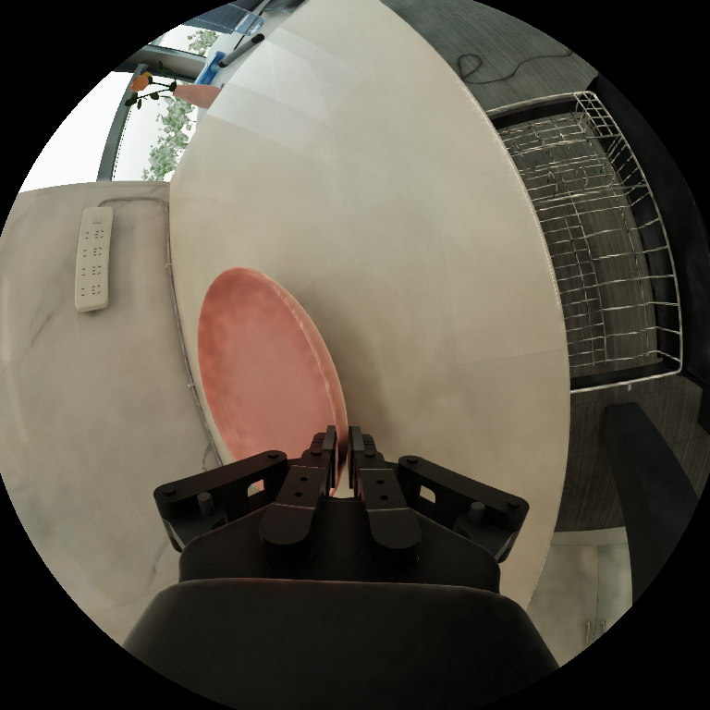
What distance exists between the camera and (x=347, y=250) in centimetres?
17.5

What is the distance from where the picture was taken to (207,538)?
48 millimetres

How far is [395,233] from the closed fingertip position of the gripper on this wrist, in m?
0.135

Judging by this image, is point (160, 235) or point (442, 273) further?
point (160, 235)

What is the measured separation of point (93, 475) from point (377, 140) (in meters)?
0.646

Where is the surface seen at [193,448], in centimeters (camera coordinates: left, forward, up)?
(34.6, 45.3, -20.1)

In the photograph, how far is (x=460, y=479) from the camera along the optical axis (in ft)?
0.279

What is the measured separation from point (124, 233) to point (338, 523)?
0.658 metres

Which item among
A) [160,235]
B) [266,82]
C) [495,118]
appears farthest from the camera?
[160,235]

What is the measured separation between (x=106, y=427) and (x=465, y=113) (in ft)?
2.119

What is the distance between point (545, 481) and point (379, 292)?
0.170 metres

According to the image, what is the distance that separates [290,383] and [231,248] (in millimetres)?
203

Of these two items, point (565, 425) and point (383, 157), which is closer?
point (565, 425)

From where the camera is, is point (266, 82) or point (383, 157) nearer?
point (383, 157)

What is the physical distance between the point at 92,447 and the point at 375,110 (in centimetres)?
63.6

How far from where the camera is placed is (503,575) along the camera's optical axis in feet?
0.478

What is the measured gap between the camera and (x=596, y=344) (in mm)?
590

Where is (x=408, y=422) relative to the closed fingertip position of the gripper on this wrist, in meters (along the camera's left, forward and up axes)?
(-0.045, 0.032, 0.004)

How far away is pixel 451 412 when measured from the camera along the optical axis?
15.5cm

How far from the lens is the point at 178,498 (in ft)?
0.194

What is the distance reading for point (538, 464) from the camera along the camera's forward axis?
12.3 centimetres

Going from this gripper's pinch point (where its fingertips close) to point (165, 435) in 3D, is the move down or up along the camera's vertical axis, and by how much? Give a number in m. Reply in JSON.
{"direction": "down", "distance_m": 0.112}

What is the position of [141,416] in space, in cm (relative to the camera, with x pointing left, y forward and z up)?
(42.1, 37.7, -12.1)

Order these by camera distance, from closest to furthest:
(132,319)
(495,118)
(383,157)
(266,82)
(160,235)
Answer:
(383,157) < (266,82) < (495,118) < (132,319) < (160,235)

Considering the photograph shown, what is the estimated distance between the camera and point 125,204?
347 millimetres

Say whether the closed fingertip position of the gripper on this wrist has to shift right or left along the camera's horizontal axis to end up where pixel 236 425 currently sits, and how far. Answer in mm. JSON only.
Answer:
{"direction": "left", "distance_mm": 120}

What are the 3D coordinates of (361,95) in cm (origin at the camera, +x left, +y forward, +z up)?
(-0.5, 13.0, 20.5)
